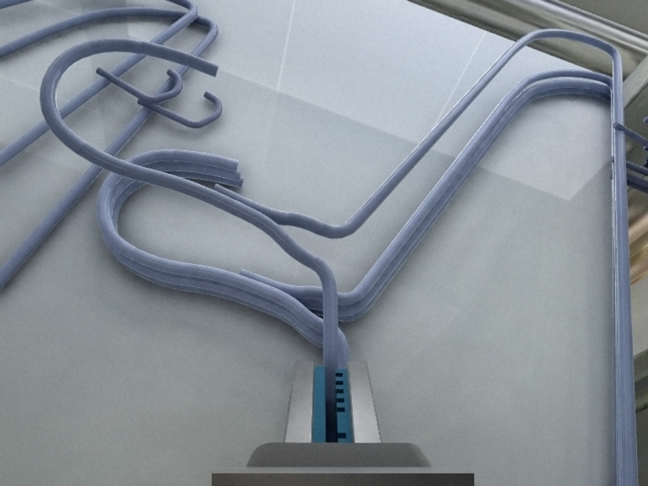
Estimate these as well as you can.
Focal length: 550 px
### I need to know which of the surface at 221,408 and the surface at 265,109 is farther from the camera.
surface at 265,109

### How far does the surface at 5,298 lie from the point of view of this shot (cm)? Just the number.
21.0

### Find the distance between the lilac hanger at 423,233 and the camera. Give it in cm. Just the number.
26.4

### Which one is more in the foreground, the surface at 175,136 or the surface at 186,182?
surface at 186,182

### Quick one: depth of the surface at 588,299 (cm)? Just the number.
26.9

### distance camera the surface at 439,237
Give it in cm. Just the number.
27.0

